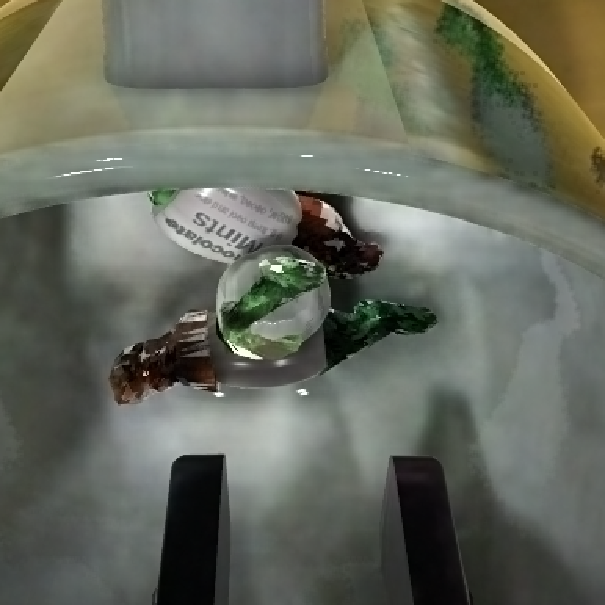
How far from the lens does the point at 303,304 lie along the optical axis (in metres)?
0.129

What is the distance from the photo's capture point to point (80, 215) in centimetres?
14.9

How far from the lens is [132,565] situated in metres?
0.148

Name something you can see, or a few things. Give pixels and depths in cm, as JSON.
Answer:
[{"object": "wrapped mint", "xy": [190, 348], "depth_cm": 14.4}]

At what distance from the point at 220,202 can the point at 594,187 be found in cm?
7.9

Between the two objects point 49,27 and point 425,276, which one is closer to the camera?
point 49,27

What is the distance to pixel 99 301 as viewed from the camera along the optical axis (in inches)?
6.35

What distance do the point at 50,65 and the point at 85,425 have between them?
10.9 cm

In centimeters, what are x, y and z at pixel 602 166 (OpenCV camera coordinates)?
(2.6, -1.2, 6.9)

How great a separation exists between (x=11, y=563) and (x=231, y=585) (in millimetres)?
42

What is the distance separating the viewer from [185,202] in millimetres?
132

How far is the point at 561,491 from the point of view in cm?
12.8

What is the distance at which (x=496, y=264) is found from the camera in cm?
15.0

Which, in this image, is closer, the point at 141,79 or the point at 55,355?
the point at 141,79

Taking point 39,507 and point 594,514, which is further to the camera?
point 39,507

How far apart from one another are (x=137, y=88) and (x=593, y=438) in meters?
0.095

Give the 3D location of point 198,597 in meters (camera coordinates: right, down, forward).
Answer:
(-0.012, 0.035, 0.091)

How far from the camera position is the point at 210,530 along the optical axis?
0.322 ft
